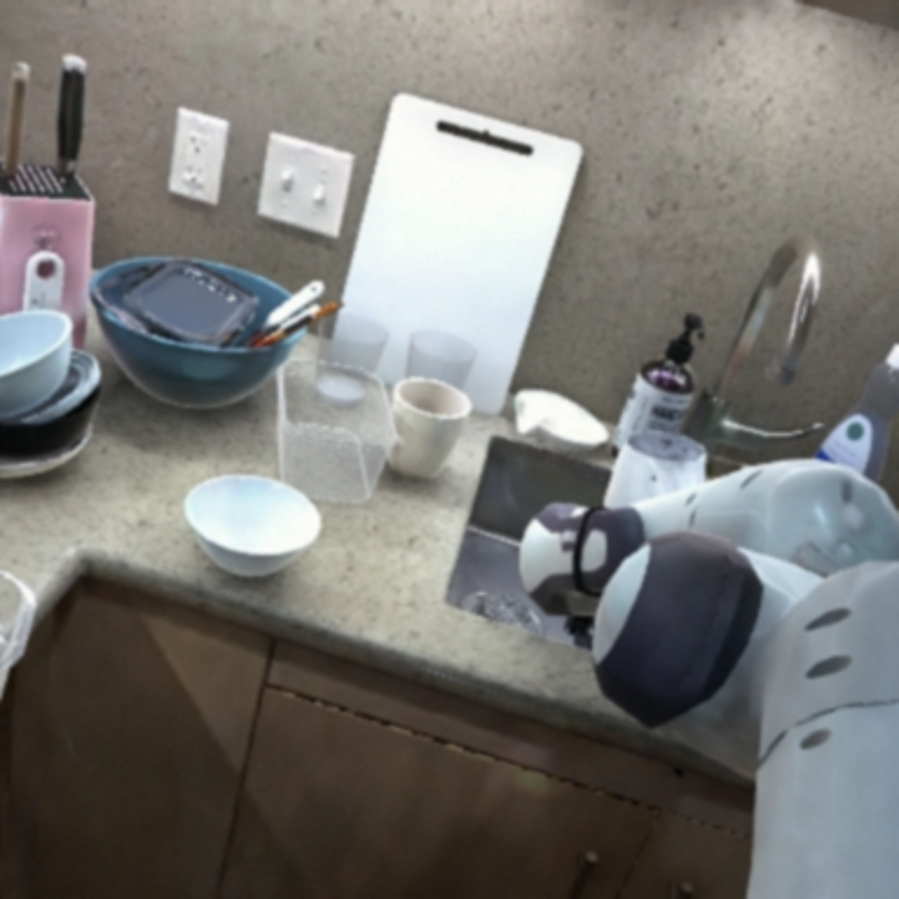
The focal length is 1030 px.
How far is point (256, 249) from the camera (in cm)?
146.3
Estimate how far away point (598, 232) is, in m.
1.363
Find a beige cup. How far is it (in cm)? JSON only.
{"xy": [434, 436], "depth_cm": 117.6}
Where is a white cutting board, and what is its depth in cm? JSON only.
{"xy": [431, 232], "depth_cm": 135.8}
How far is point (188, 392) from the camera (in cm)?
119.2
